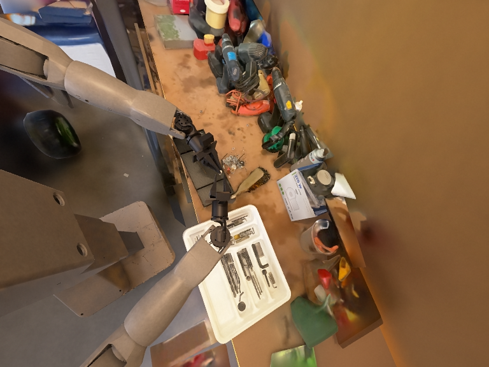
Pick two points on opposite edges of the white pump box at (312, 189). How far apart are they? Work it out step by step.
Actual size ≈ 29.0 cm
Edge pixels: (283, 201), (345, 177)
Apparent size = √((345 - 283)² + (201 - 177)²) = 66 px
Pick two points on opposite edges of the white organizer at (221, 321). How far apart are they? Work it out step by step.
Actual size ≈ 31.7 cm
Edge pixels: (199, 288), (276, 257)
Apparent size = √((276 - 199)² + (288 - 257)²) = 83 px
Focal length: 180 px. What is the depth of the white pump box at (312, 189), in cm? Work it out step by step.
Distance = focal length · actual size / apparent size = 180 · 29.0 / 66 = 79.1 cm
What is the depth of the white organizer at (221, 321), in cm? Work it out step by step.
Distance = focal length · actual size / apparent size = 180 · 31.7 / 83 = 68.7 cm
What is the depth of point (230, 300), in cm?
66.9
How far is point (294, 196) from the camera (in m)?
0.793
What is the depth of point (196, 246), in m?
0.532
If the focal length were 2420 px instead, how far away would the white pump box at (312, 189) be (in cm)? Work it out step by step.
Distance = focal length · actual size / apparent size = 2420 · 29.0 / 66 = 1063.3 cm
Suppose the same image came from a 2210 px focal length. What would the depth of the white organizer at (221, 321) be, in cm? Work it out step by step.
Distance = focal length · actual size / apparent size = 2210 · 31.7 / 83 = 844.1 cm
